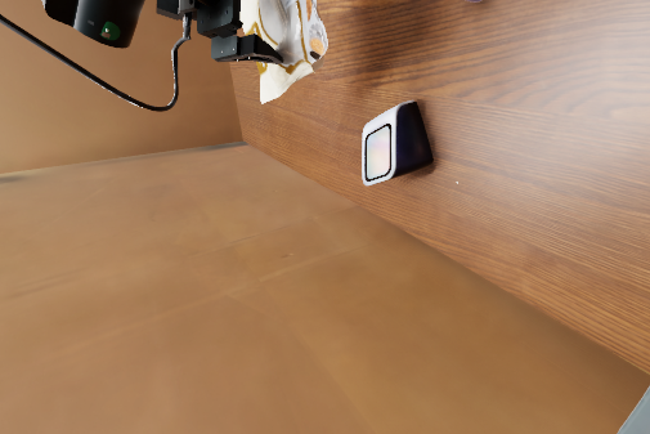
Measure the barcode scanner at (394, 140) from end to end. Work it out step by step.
Actual size: about 10.5 cm
Edges: (363, 151), (425, 131)
Apparent size = sqrt((425 - 363)^2 + (151 - 131)^2) = 65 px
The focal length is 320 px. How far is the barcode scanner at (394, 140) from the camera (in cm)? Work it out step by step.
Distance from the camera = focal length * actual size / apparent size = 320 * 10.5 / 65 = 51.7 cm
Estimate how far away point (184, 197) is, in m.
0.75
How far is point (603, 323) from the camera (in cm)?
38.5
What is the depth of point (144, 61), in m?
0.96
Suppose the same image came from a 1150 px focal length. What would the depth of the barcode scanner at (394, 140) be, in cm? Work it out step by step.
Distance from the camera = focal length * actual size / apparent size = 1150 * 10.5 / 65 = 185.8 cm
